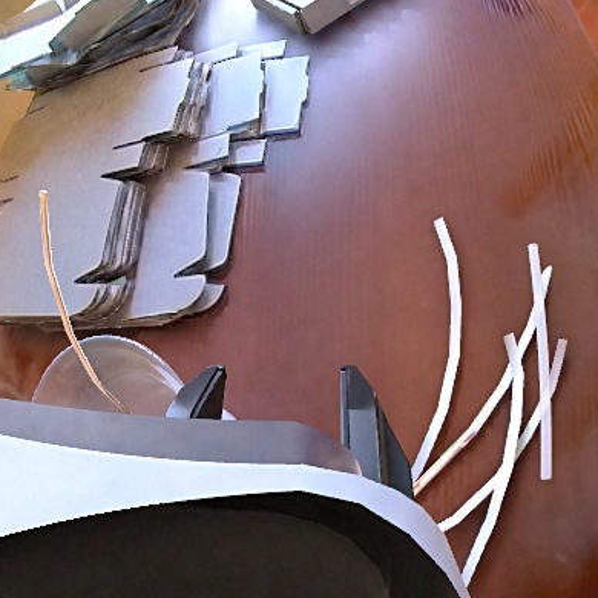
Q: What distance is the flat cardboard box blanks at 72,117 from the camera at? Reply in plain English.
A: Looking through the camera, the flat cardboard box blanks at 72,117 is about 13.1 inches away.
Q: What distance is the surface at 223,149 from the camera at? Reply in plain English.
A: Looking through the camera, the surface at 223,149 is about 11.4 inches away.
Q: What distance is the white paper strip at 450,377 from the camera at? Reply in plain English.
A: Looking through the camera, the white paper strip at 450,377 is about 8.4 inches away.
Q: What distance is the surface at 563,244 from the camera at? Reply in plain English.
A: Looking through the camera, the surface at 563,244 is about 8.5 inches away.
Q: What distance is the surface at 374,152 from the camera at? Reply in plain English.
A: Looking through the camera, the surface at 374,152 is about 10.5 inches away.
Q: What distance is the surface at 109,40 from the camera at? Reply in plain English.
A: Looking through the camera, the surface at 109,40 is about 12.9 inches away.
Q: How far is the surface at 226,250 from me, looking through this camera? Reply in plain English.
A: The surface at 226,250 lies at roughly 10.8 inches from the camera.
